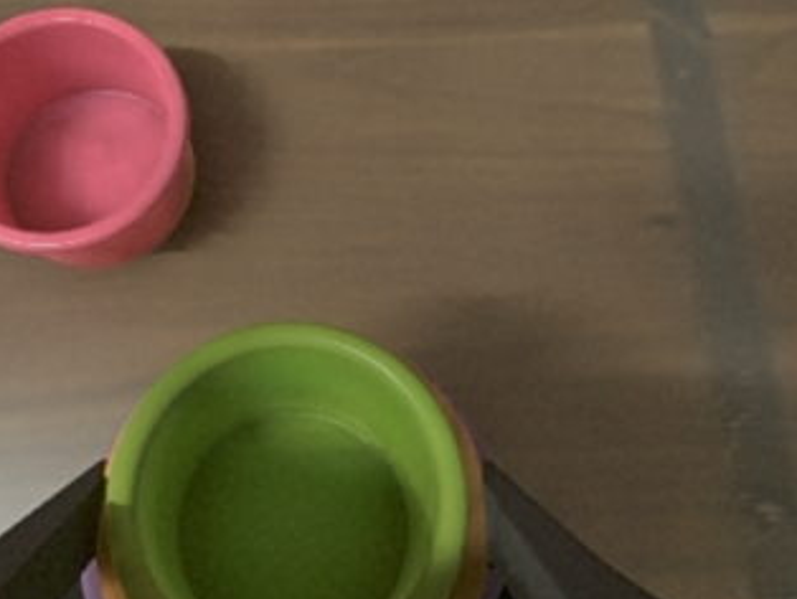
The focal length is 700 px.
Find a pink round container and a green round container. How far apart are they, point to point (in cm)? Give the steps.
Pink round container: pixel (39, 95), depth ≈ 21.4 cm
Green round container: pixel (270, 559), depth ≈ 12.2 cm
Offset across the image ≈ 12.8 cm
Depth offset = 21.4 − 12.2 = 9.2 cm
Total distance = √(offset across the image² + depth offset²) = √(12.8² + 9.2²) = 15.8 cm
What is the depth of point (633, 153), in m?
0.220
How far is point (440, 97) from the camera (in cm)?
22.5
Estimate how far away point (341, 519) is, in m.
0.126
